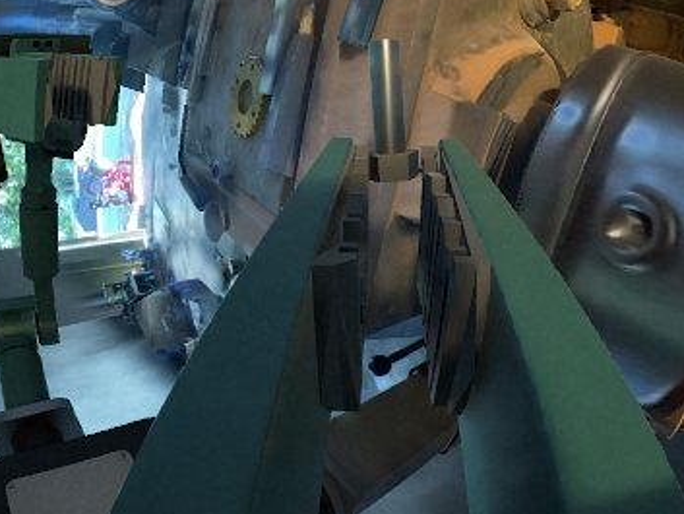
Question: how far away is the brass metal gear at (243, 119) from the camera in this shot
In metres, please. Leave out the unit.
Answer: 0.341

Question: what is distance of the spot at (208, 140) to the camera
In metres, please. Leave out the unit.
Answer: 0.441

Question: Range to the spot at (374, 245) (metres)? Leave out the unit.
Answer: 0.245

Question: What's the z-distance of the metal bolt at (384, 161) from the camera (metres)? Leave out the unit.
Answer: 0.071

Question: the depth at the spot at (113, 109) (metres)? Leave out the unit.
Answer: 0.115

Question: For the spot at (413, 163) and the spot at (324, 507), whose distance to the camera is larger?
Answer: spot at (324, 507)

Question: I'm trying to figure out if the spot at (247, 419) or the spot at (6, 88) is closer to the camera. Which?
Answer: spot at (247, 419)

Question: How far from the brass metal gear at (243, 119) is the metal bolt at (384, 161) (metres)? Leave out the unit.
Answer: 0.309

